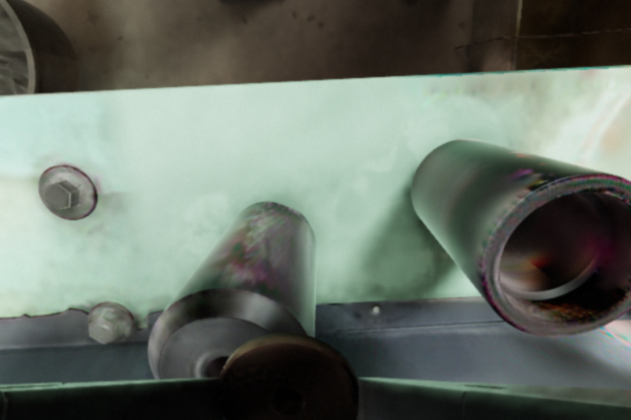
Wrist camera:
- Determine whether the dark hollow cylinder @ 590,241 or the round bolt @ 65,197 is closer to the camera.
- the dark hollow cylinder
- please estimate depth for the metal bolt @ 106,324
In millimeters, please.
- roughly 198 mm
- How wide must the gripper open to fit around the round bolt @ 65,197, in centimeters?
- roughly 3.2 cm
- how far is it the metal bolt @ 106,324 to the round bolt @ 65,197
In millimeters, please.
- roughly 77 mm
